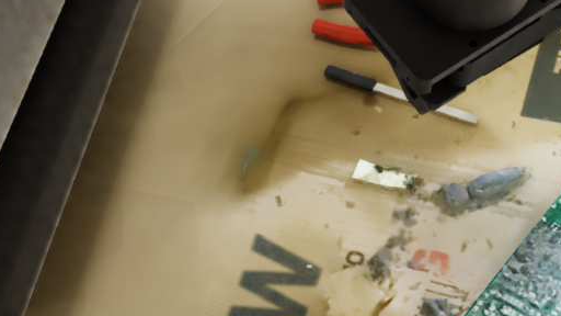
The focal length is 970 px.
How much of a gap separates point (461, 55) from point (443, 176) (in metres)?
0.189

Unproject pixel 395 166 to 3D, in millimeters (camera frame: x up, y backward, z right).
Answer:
(-5, -628, 73)

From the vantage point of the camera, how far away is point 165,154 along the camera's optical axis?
65.9 centimetres

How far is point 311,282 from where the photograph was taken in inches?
22.99

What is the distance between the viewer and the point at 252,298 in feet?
1.910

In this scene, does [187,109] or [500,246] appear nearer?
[500,246]

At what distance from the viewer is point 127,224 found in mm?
628

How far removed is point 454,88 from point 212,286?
0.209 m

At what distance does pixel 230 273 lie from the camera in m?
0.595

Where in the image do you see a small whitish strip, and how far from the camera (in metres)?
(391, 177), 0.620 metres

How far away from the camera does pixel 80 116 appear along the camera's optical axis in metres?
0.586

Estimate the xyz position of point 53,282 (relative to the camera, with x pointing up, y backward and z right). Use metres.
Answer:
(-0.079, -0.607, -0.144)

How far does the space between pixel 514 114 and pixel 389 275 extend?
14.5 cm

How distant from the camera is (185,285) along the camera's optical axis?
0.594 m

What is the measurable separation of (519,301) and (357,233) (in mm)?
113

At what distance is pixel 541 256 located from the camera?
0.542 metres

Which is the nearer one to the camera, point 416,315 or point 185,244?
point 416,315
